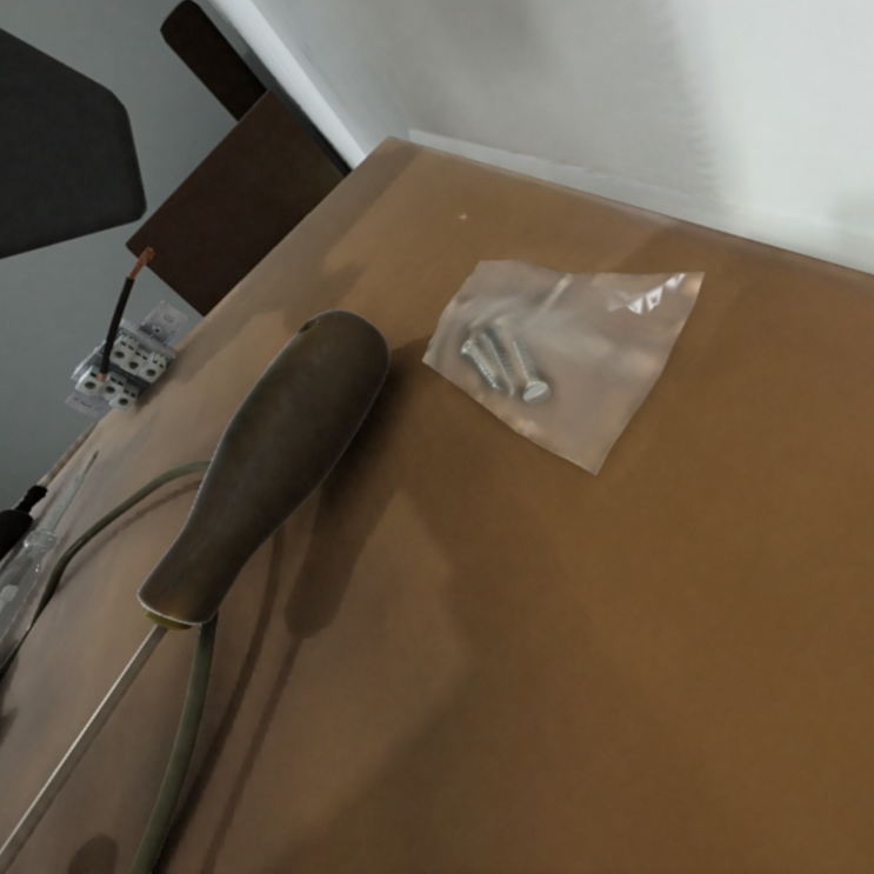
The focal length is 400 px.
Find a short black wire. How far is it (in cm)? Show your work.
Location: (127, 292)
Endpoints: (98, 370), (148, 247)
Apparent size = √((148 - 98)² + (370 - 247)²) = 133 px
True size ≈ 8.4 cm
Depth = focal length · true size / apparent size = 400 · 8.4 / 133 = 25.3 cm
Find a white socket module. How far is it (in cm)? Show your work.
Location: (140, 355)
Endpoints: (79, 411), (176, 310)
Apparent size = √((176 - 79)² + (411 - 310)²) = 140 px
True size ≈ 9.8 cm
Depth = focal length · true size / apparent size = 400 · 9.8 / 140 = 28.0 cm
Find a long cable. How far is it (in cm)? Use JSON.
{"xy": [154, 831], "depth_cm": 7.3}
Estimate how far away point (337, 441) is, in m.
0.09
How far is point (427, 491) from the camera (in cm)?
8.5
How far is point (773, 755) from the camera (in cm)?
4.0
